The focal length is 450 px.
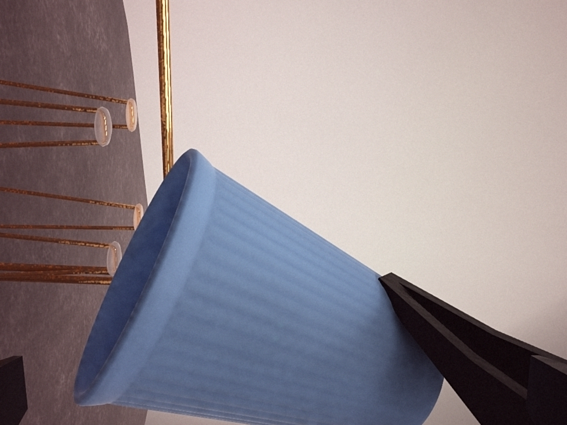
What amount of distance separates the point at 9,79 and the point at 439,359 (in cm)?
43.7

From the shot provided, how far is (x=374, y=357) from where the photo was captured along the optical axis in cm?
13.3

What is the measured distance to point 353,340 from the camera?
13.0 centimetres

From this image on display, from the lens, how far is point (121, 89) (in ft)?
2.503

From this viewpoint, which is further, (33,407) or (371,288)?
(33,407)

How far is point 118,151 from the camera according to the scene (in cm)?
76.1

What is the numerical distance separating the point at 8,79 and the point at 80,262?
272mm

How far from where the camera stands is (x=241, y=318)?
0.112 metres

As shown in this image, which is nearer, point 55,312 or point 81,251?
point 55,312

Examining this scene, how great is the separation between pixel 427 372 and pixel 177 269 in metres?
0.090

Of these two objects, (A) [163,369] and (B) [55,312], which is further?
(B) [55,312]

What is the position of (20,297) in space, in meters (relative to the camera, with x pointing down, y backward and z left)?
(0.085, -0.446, 0.260)

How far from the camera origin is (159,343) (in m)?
0.104

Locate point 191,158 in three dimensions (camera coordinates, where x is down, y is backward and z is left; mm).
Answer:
(-15, -124, 25)

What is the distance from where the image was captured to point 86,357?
0.145 meters

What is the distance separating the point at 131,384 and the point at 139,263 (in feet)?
0.224

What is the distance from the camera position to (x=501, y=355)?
0.142 m

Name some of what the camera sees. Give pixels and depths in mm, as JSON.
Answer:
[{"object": "gold wire cup rack", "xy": [102, 123], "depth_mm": 235}]
